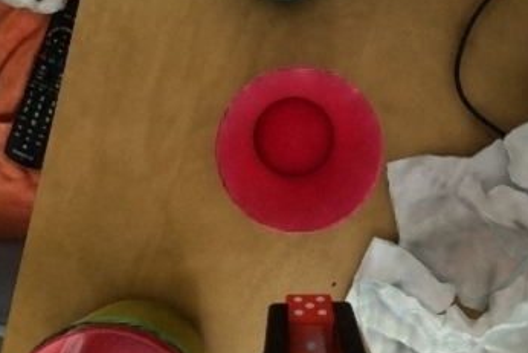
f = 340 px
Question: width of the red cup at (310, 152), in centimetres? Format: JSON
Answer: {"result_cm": 7.8}

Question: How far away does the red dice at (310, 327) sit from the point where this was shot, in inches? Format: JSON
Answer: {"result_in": 3.8}

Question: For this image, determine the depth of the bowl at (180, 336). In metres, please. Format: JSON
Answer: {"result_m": 0.219}

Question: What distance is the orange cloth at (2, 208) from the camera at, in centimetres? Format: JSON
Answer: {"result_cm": 43.4}

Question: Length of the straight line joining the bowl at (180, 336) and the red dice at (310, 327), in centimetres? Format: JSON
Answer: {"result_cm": 15.9}

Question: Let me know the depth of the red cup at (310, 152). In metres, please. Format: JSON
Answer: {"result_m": 0.236}

